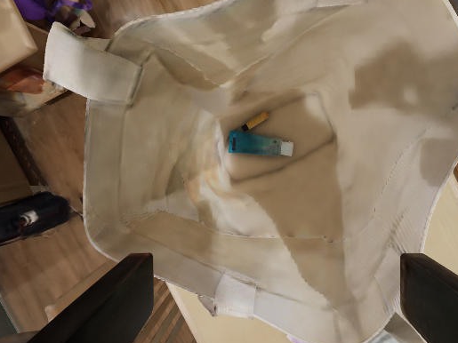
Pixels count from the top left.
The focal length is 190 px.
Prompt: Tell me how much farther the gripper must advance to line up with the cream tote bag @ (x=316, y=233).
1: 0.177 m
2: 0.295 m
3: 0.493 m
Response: 1

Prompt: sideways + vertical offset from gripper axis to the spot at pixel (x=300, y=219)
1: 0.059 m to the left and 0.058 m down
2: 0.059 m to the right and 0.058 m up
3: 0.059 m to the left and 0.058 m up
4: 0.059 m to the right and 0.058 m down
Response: 4

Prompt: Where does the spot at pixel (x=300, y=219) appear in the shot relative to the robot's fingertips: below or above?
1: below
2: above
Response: 2

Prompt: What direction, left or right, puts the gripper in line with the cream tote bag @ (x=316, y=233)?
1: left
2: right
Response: 2

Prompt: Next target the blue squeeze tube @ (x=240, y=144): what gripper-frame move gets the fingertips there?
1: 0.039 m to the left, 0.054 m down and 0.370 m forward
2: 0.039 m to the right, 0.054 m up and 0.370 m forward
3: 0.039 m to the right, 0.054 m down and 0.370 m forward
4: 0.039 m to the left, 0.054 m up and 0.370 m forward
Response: 4

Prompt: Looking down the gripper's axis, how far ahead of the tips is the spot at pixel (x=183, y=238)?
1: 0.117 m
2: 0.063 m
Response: 1

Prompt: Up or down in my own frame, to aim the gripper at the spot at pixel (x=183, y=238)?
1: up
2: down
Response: 2

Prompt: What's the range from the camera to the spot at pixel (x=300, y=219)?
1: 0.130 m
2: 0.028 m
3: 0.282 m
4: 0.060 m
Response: 3

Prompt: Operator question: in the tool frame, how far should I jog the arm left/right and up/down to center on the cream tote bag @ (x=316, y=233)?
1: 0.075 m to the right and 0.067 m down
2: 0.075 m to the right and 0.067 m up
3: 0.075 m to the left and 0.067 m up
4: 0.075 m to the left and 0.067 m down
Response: 1

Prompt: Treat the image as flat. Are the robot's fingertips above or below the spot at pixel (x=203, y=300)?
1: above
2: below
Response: 1

